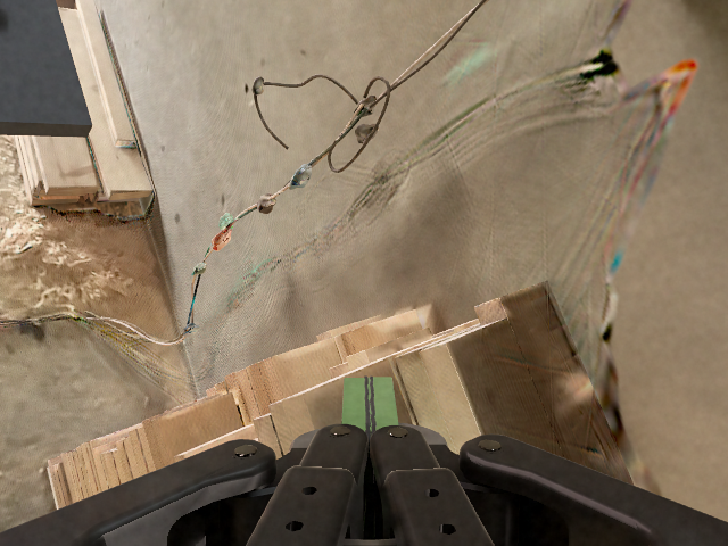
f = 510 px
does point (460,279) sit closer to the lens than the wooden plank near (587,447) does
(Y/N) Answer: N
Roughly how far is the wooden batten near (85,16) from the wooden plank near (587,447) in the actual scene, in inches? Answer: Approximately 51.0 inches
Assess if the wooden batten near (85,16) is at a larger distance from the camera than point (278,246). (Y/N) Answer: Y
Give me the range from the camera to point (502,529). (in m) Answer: Approximately 0.097 meters
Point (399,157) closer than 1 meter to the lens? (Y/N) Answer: Y
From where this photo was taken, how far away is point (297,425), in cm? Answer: Approximately 36.1 centimeters
